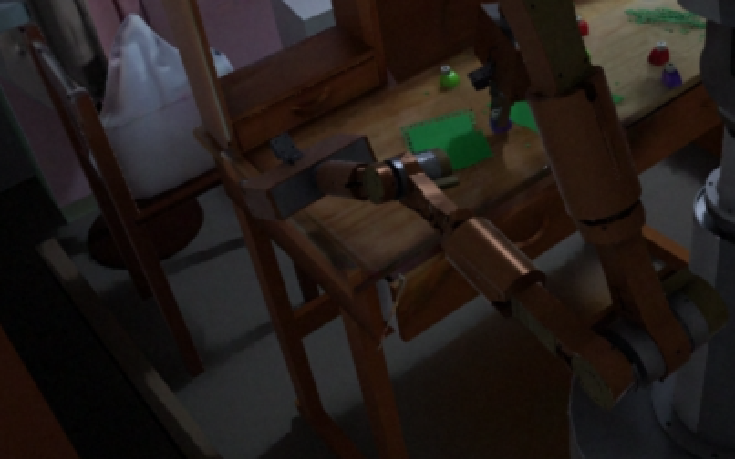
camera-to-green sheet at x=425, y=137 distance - 140 cm
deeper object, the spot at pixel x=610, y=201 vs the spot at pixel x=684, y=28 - The spot at pixel x=684, y=28
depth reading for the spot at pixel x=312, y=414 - 196 cm
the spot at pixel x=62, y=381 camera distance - 224 cm
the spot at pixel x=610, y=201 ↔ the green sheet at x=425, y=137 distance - 69 cm
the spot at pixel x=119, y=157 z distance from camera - 180 cm
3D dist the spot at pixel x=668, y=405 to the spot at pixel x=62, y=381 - 145 cm
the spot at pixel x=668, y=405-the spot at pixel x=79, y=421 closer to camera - The spot at pixel x=668, y=405
